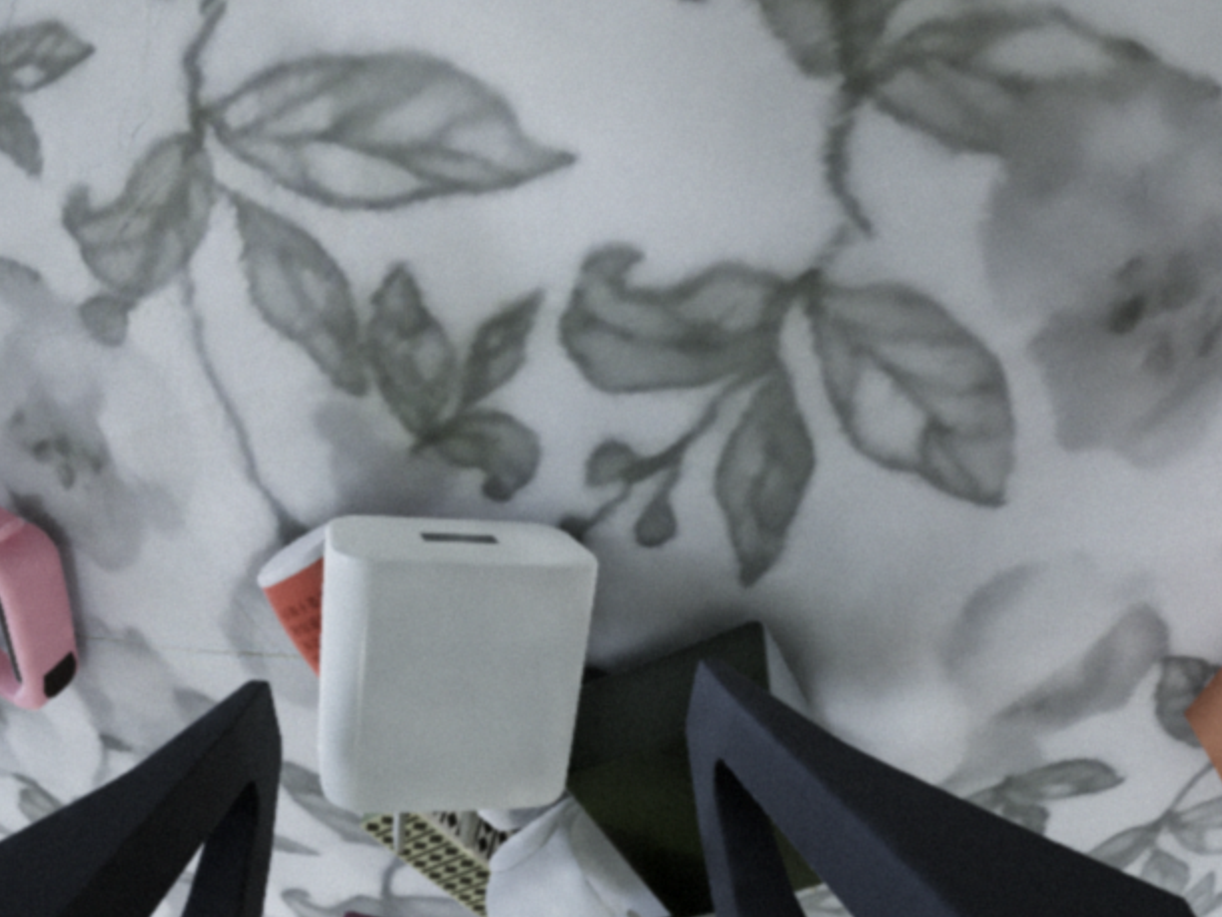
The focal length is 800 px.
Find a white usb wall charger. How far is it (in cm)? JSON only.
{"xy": [422, 626], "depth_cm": 11.2}
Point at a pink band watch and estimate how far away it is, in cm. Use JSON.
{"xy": [38, 620], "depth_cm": 16.5}
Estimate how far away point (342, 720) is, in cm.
11.4
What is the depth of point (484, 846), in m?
0.17
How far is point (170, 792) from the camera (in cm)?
7.2
